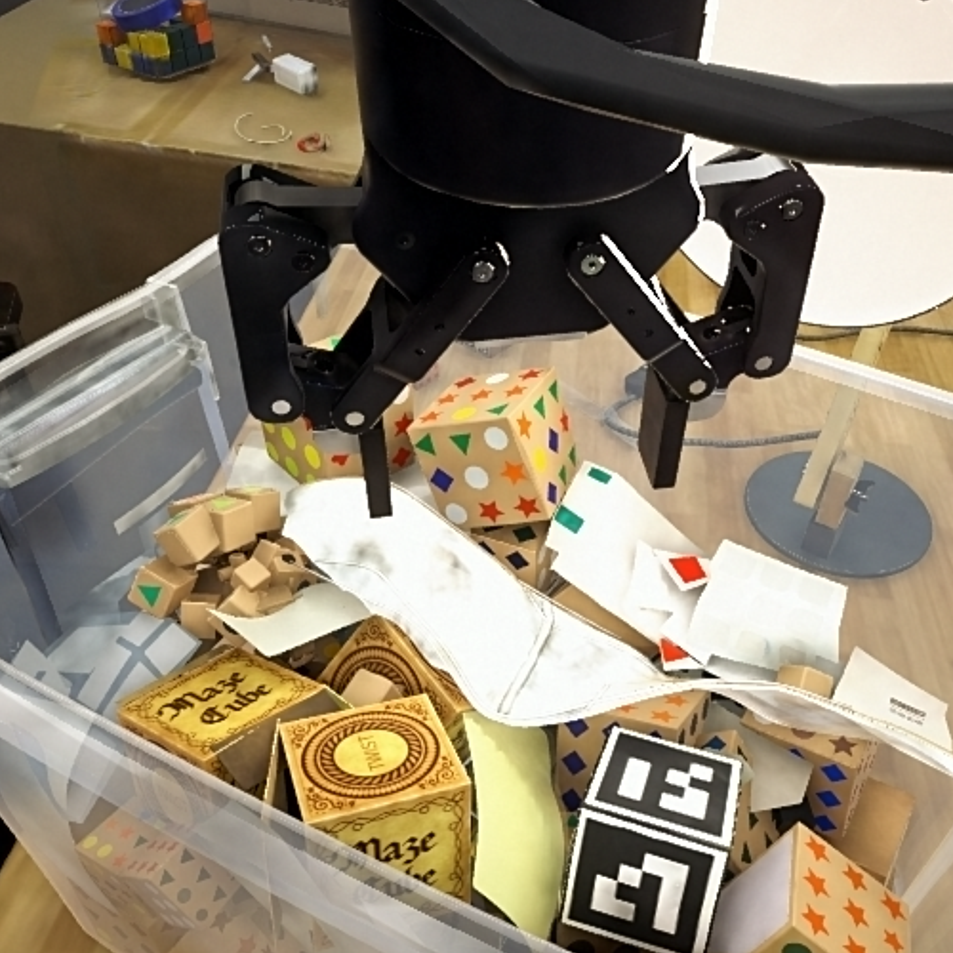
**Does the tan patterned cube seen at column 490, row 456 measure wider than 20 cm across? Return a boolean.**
false

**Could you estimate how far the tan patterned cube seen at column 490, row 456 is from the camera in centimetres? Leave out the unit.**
43.6

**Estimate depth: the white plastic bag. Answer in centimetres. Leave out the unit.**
41.2

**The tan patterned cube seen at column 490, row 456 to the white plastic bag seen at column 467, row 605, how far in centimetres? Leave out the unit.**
7.0

